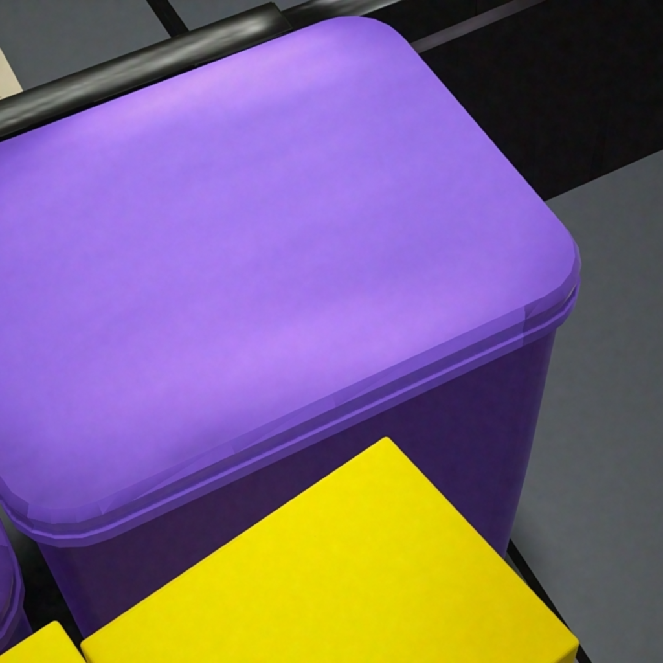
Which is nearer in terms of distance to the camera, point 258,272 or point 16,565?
point 16,565

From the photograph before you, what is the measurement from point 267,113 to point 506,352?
0.304ft

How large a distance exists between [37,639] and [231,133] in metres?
0.155

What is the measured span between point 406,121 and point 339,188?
1.15 inches

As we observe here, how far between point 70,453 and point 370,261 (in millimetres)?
86

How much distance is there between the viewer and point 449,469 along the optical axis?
36.8 cm

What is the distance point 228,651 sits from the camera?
24.9 centimetres

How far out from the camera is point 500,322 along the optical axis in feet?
1.040

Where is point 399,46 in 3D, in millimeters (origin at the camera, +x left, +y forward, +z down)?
(-19, 373, -79)

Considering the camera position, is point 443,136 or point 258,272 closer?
point 258,272

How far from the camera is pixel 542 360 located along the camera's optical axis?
34.8 cm

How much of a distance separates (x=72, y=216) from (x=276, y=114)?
0.061 meters

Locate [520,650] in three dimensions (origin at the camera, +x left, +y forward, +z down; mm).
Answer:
(-35, 248, 58)

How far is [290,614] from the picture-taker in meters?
0.253

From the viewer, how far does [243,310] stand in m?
0.320

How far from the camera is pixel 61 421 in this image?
0.303 metres

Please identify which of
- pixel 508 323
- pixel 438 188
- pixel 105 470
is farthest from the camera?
pixel 438 188

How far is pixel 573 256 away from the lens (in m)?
0.327

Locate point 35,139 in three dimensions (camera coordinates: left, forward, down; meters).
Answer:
(0.078, 0.356, -0.051)

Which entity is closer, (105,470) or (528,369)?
(105,470)

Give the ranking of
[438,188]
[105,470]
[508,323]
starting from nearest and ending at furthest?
[105,470]
[508,323]
[438,188]

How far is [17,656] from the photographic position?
0.247 m

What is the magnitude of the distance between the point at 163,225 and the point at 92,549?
8.2cm
